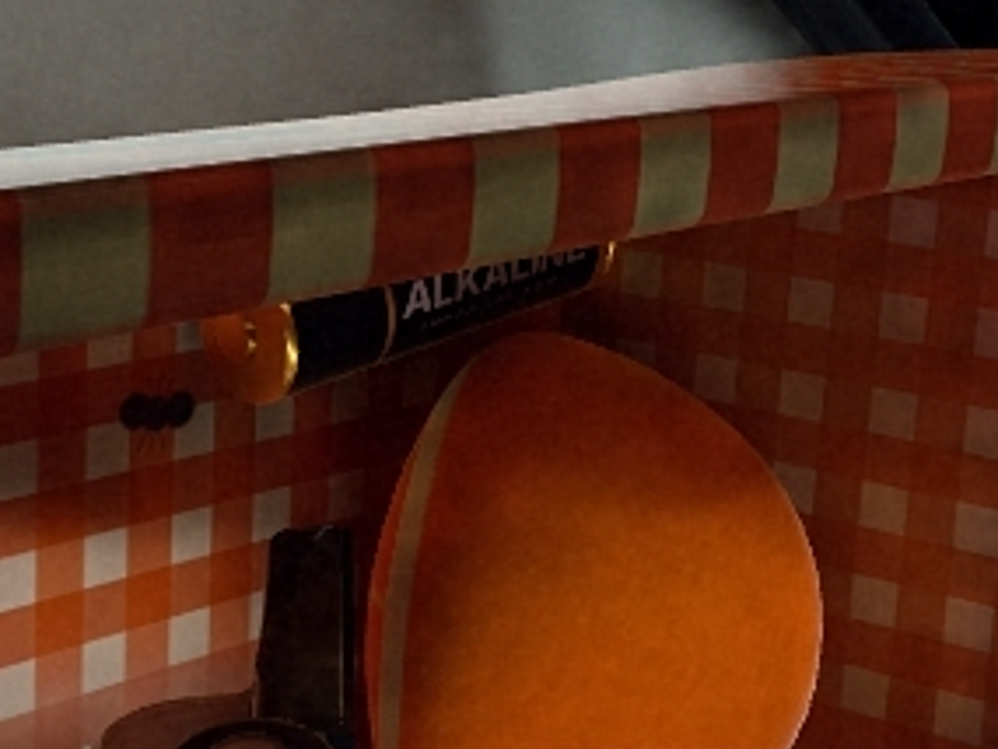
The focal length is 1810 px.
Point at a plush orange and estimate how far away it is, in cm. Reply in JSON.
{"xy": [649, 663], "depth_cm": 16.2}
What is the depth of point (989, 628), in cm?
19.4
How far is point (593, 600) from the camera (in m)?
0.161
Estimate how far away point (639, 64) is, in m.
0.238
